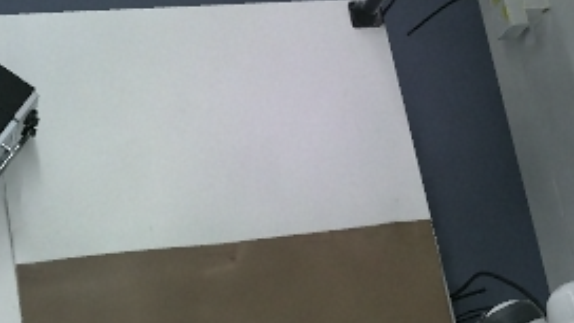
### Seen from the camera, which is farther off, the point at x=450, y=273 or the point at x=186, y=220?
the point at x=450, y=273

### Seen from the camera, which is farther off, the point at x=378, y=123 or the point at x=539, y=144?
the point at x=539, y=144

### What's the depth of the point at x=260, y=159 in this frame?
2.64 metres

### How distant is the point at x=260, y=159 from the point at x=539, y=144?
1.13 metres

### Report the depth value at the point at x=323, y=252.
2.60 metres

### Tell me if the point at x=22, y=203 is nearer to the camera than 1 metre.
no

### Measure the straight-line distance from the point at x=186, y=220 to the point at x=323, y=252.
0.26 metres

